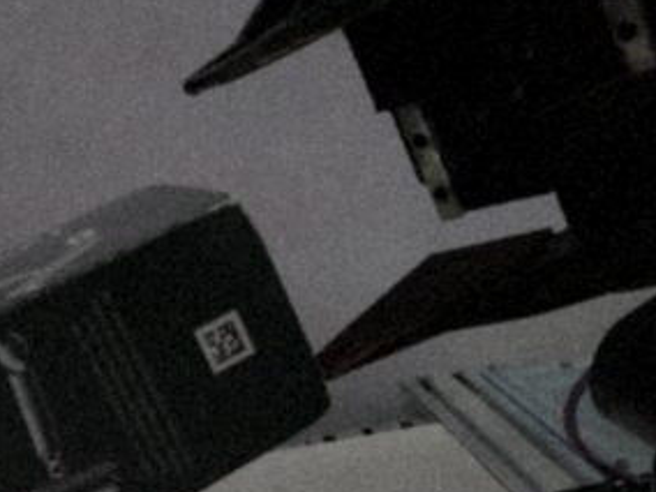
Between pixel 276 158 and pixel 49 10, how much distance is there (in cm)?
18.3

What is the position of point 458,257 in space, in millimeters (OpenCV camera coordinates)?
(43, 4, 323)

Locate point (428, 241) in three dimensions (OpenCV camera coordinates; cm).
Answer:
(7.7, -0.3, 74.7)

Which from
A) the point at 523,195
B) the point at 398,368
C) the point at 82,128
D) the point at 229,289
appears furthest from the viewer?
the point at 398,368

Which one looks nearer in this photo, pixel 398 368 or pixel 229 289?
pixel 229 289

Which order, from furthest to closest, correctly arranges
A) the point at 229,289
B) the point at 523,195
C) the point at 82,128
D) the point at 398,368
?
the point at 398,368 → the point at 82,128 → the point at 523,195 → the point at 229,289

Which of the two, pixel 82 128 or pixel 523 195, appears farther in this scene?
pixel 82 128

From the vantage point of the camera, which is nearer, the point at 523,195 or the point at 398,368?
the point at 523,195

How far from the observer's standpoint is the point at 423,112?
33.2cm

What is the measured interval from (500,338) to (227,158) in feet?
0.880

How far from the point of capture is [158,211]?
226 mm

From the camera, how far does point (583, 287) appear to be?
290 mm

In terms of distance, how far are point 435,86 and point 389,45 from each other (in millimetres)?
20

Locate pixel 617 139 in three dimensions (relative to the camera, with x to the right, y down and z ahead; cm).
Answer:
(8.6, -3.1, 29.3)

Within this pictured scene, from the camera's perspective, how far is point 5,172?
0.644 meters

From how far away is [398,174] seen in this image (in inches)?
28.63

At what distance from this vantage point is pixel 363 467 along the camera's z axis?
24.89 inches

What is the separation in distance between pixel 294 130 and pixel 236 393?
1.646ft

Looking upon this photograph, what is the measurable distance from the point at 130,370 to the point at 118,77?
485 mm

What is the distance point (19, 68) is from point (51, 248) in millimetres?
431

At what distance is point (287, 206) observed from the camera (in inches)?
27.87

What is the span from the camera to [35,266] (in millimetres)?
222

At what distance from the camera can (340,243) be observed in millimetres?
726
